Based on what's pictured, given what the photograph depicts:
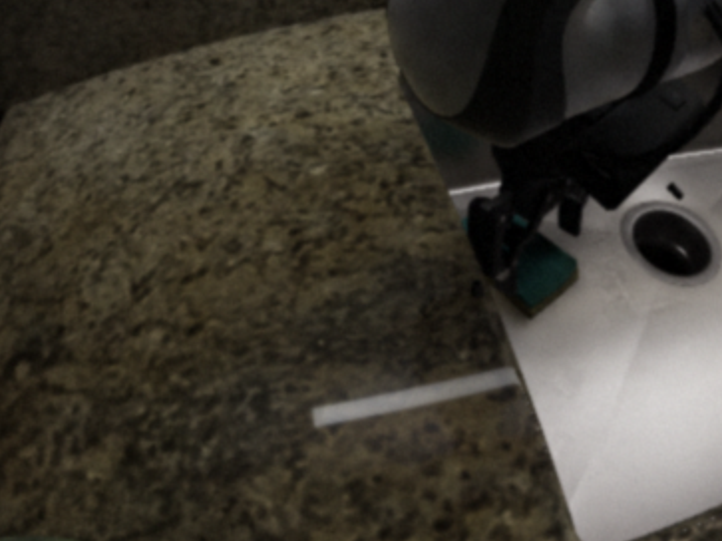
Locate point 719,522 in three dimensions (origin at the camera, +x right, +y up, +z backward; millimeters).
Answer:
(171, -116, -210)

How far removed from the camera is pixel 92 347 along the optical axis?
0.307 m

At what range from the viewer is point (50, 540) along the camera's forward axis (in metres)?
0.229

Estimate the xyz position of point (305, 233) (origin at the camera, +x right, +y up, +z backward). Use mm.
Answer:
(-34, 23, -345)

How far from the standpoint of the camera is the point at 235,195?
0.374 m

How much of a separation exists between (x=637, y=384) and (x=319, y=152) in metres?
0.318

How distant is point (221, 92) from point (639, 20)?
0.362 meters

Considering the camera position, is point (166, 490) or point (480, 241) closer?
point (166, 490)

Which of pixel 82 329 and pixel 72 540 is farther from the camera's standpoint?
pixel 82 329

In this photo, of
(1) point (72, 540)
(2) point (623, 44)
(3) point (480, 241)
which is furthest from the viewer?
(3) point (480, 241)

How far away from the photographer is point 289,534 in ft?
0.763

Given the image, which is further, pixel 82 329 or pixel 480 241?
pixel 480 241

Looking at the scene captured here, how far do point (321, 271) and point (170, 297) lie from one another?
9.3 cm

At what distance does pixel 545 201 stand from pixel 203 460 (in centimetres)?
29.9

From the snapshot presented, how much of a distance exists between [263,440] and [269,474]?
0.018 meters

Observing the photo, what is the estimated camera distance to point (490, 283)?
0.494 metres

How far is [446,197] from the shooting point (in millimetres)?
353

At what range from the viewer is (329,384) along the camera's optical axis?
279 mm

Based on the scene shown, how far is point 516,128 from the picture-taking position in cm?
20.6

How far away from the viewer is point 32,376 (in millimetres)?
297

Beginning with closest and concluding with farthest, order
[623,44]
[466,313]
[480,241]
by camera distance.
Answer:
[623,44] → [466,313] → [480,241]

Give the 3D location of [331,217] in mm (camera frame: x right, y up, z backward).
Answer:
(-19, 33, -352)

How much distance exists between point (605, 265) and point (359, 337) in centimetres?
32.0
